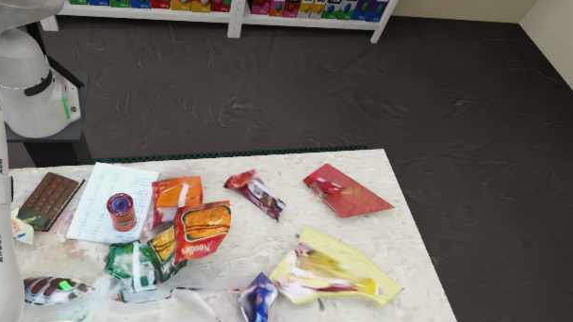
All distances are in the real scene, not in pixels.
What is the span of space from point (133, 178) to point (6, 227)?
604 millimetres

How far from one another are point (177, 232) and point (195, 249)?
0.228 ft

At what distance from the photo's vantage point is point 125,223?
0.856 m

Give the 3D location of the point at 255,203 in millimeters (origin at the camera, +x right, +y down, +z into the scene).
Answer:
(-79, 110, 998)

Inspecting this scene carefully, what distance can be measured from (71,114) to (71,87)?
0.097 m

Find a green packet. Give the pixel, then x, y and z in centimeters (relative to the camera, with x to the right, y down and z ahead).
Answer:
(136, 275), at (-31.6, 24.1, 81.4)

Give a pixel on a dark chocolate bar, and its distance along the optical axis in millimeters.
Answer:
(43, 201), 874 millimeters

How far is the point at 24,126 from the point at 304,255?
73.8 centimetres

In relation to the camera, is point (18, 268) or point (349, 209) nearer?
point (18, 268)

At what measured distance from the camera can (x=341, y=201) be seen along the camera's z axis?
1041 mm

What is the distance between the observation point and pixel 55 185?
90.0cm

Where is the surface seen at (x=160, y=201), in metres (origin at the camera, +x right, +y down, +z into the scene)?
(-0.300, 0.098, 0.923)

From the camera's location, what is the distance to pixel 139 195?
0.945 meters

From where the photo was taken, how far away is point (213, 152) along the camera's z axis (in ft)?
7.252

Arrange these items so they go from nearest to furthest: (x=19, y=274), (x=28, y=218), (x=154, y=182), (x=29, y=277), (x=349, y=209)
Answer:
(x=19, y=274), (x=29, y=277), (x=28, y=218), (x=154, y=182), (x=349, y=209)

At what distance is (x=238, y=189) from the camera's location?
99.2cm

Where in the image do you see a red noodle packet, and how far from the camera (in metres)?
(205, 235), 0.798 metres

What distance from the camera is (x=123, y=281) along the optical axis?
80.2cm

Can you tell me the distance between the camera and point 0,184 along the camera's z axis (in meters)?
0.366

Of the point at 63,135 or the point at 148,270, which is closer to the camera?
the point at 148,270
